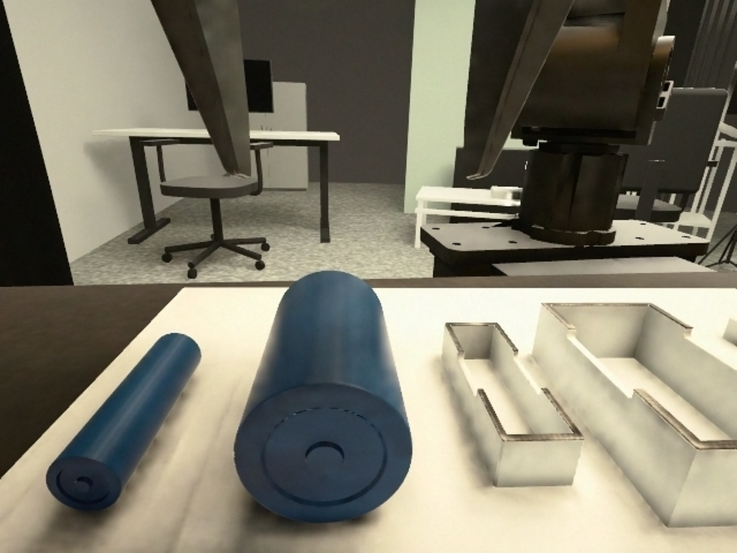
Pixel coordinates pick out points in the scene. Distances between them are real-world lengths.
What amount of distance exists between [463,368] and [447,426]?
0.017m

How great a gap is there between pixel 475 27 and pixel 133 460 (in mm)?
121

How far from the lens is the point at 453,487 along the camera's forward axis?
92mm

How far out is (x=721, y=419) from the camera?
0.367 feet

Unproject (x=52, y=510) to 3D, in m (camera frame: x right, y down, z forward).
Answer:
(-0.065, 0.048, 0.085)

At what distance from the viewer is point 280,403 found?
72 millimetres

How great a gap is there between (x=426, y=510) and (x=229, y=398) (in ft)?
0.209

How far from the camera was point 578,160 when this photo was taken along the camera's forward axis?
0.858 feet

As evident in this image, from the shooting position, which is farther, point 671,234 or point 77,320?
point 671,234

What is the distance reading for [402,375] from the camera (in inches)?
5.23

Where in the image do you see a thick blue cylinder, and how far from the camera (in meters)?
(302, 425), 0.075 meters

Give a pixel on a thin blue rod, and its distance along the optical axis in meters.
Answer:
[111, 462], 0.082 meters

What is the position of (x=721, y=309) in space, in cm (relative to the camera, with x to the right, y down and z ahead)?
(16.1, 1.5, 18.7)

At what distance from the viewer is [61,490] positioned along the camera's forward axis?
0.082 m

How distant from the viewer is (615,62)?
0.716 ft

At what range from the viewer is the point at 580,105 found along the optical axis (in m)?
0.238

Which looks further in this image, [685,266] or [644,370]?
[685,266]

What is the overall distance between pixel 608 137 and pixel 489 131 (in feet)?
0.725

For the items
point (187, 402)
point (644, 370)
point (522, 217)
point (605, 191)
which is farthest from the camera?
point (522, 217)
